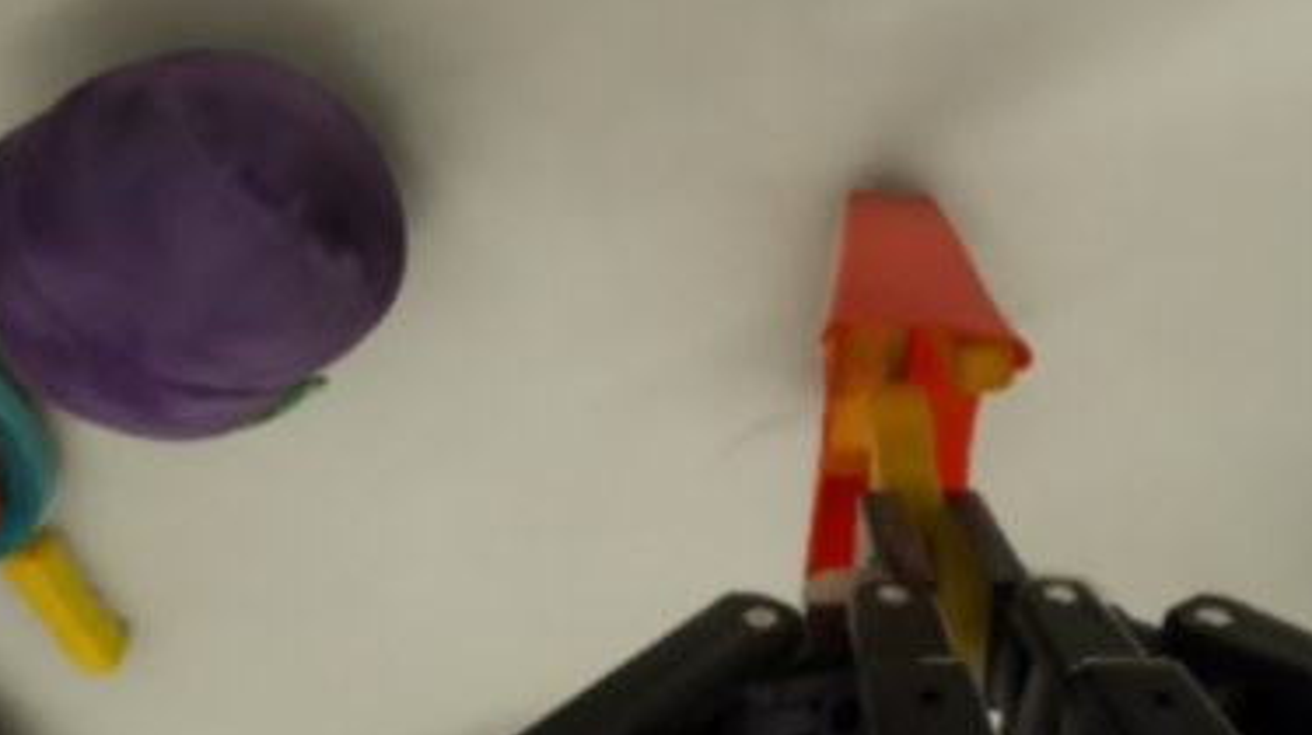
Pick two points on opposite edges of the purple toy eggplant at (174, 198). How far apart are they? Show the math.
Physical size ~ 6.9 cm
Edge pixels: (129, 63), (250, 426)
Apparent size = sqrt((250 - 129)**2 + (426 - 63)**2) = 383 px
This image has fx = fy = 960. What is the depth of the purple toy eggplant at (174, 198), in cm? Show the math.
Depth = focal length * physical size / apparent size = 960 * 6.9 / 383 = 17.3 cm
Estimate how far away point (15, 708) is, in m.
0.33
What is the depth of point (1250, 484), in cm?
27.5
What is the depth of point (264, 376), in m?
0.18
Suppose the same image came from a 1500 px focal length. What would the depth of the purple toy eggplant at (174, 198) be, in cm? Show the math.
Depth = focal length * physical size / apparent size = 1500 * 6.9 / 383 = 27.0 cm
